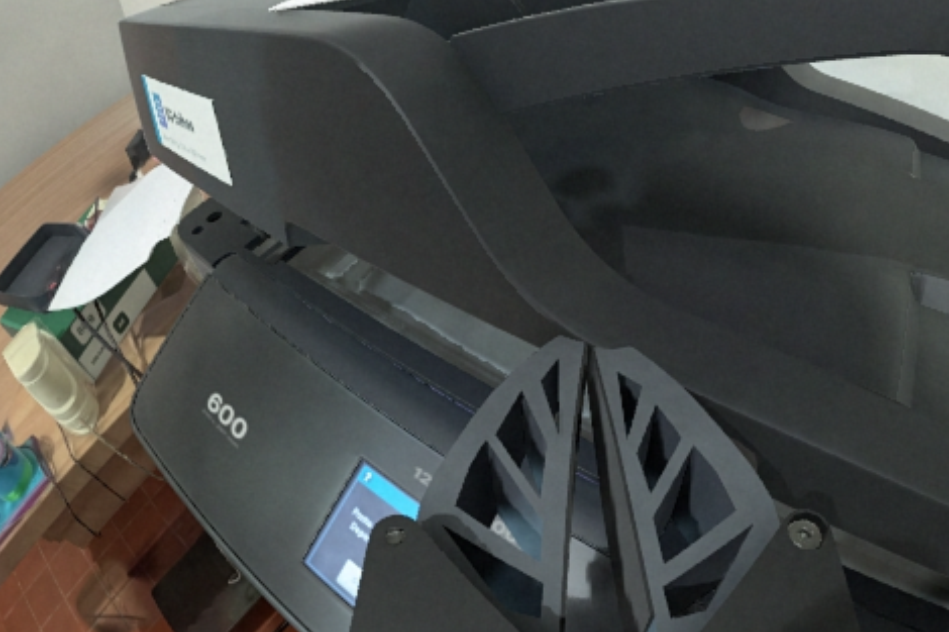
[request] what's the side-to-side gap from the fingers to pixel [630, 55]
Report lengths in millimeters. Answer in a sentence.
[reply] Relative to the jaws, the side-to-side position of pixel [630, 55] is 7 millimetres right.
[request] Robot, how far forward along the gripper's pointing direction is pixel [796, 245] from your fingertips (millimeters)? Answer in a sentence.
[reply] Moving straight along its axis, the tool tip reaches the level of pixel [796, 245] after 51 millimetres.
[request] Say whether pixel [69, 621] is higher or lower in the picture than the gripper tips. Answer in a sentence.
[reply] Pixel [69, 621] is lower in the picture.
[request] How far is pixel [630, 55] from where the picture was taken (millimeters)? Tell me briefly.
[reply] The photo places pixel [630, 55] at a depth of 96 millimetres.
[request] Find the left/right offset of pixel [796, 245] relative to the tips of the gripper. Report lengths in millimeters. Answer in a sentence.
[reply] The TCP must translate sideways to align with pixel [796, 245], by 71 millimetres right.
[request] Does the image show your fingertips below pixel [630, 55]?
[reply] Yes.
